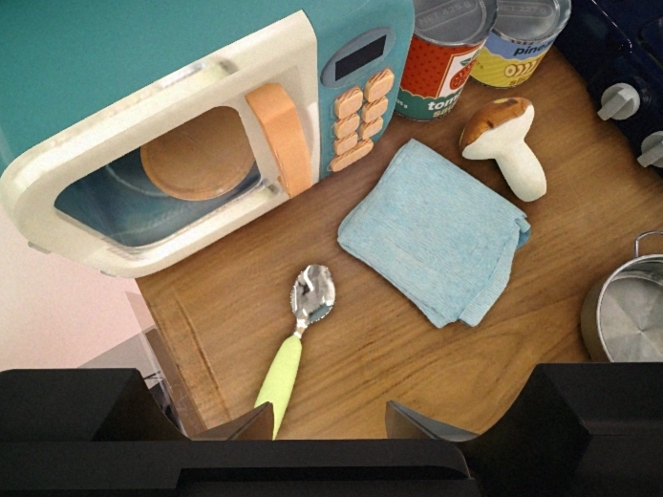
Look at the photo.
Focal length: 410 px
* **the light blue folded towel seen at (454, 213) z-depth:** 12 inches.
* **point (227, 205) z-depth:** 12 inches.
* **the toy mushroom seen at (496, 136) z-depth:** 12 inches.
* **point (158, 128) z-depth:** 7 inches.
* **point (429, 51) z-depth:** 11 inches.
